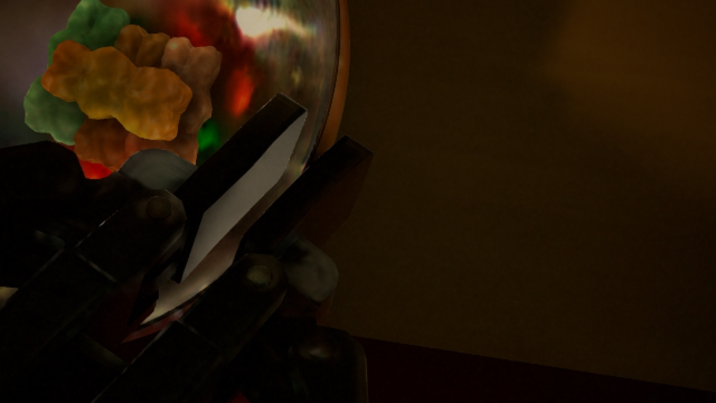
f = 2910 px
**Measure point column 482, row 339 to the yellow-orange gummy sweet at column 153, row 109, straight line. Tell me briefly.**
Estimated: 0.085 m.

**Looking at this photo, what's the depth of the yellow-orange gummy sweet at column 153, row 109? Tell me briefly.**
Maybe 0.602 m.

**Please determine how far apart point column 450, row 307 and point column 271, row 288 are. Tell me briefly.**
0.103 m

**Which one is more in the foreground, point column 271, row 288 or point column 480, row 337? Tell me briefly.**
Point column 271, row 288 is closest.

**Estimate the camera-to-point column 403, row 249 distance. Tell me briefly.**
It's roughly 0.628 m from the lens.

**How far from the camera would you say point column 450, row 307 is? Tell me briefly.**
About 0.621 m from the camera.

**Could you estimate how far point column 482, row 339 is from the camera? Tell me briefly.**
0.617 m.

